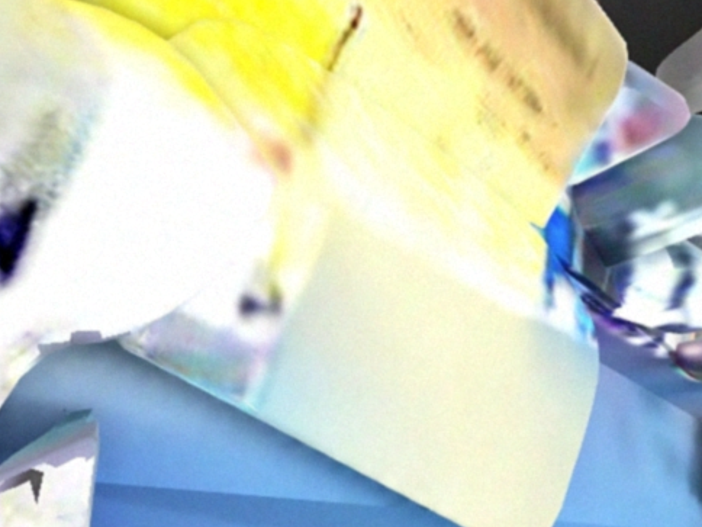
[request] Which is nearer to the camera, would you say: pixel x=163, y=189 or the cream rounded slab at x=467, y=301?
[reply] Pixel x=163, y=189
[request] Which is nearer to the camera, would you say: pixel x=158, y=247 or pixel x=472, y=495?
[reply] Pixel x=158, y=247
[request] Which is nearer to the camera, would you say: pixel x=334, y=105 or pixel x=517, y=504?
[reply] Pixel x=334, y=105
